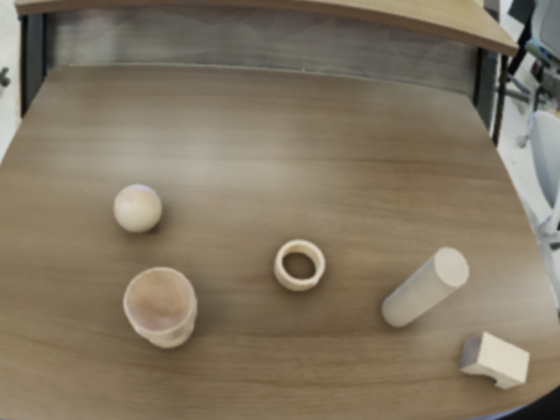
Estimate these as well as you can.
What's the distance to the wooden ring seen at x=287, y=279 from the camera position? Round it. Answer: 29 centimeters
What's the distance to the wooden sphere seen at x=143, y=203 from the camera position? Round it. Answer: 28 centimeters
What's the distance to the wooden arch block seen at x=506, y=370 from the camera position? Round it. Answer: 26 centimeters
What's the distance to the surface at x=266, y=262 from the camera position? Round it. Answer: 31 centimeters
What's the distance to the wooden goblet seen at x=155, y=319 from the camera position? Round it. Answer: 23 centimeters
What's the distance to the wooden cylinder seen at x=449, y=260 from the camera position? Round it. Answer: 23 centimeters
